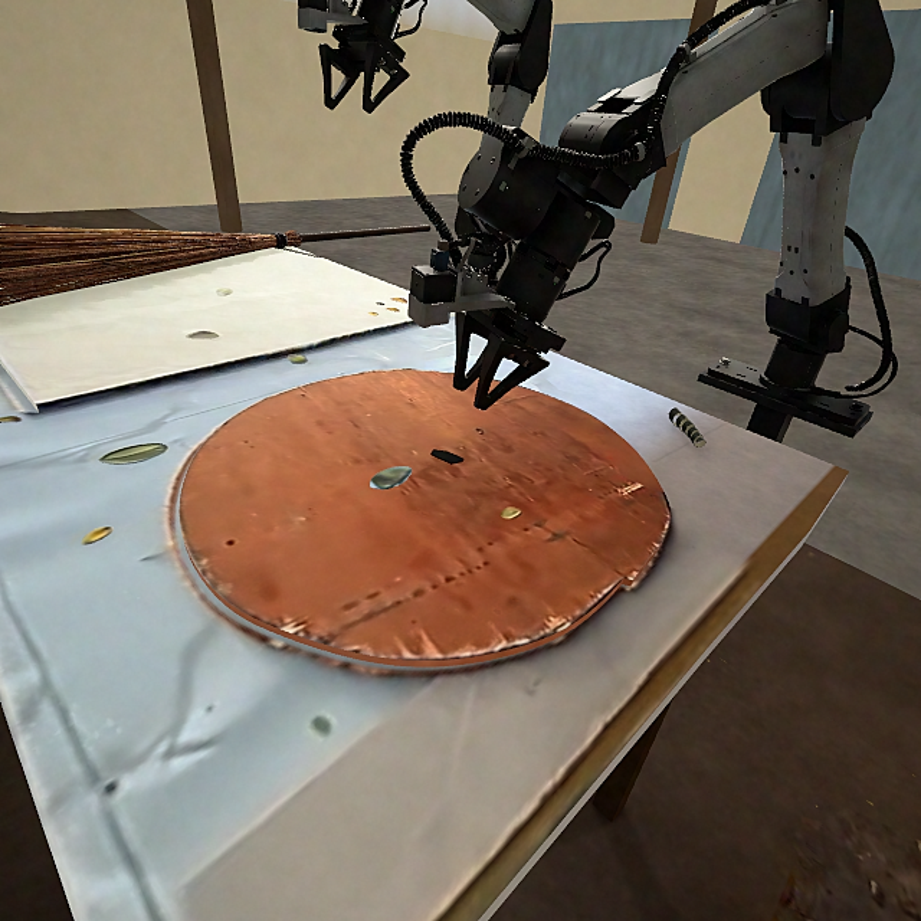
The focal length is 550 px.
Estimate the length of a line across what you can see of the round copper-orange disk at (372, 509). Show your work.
Actual span ≈ 43.3 cm
Edges: (185, 476), (650, 560)
Span in pixels = sqrt((650 - 185)^2 + (560 - 476)^2) = 473 px
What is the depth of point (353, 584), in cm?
42.4
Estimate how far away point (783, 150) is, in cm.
58.4
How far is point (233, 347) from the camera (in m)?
0.787
